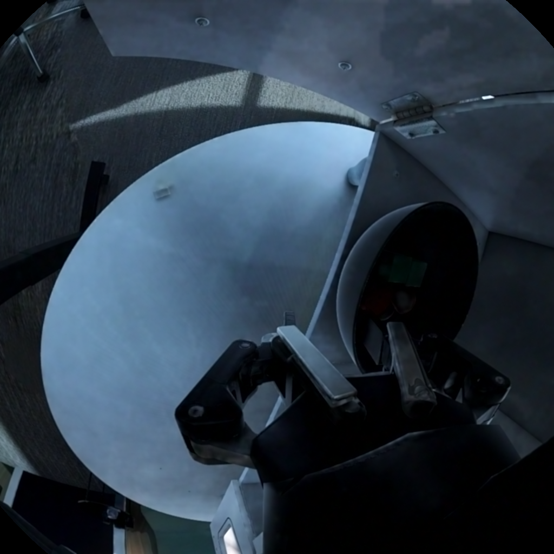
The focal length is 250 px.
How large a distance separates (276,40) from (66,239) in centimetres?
78.0

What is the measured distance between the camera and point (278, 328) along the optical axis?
0.12 meters

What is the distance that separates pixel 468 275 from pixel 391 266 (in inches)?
4.03

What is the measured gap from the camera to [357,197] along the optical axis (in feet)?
0.69

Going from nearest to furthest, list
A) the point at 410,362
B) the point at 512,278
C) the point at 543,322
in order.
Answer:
the point at 410,362 → the point at 543,322 → the point at 512,278

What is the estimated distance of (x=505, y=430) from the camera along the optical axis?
16.1cm

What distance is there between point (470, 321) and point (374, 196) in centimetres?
27.3

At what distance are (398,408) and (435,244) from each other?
8.45 inches

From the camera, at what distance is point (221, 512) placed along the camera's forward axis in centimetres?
29.5

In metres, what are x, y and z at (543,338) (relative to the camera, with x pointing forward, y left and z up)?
(0.180, -0.350, -0.080)

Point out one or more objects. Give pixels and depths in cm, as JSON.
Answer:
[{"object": "green block", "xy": [390, 262], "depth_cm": 20.4}]

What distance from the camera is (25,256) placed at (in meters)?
0.35

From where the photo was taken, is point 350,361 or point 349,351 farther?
point 350,361

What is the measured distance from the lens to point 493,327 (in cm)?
26.0

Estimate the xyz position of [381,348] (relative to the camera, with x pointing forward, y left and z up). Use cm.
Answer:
(12.9, -6.0, -4.1)

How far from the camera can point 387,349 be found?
12.3cm

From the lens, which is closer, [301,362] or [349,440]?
[349,440]

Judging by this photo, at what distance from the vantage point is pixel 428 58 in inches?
3.31
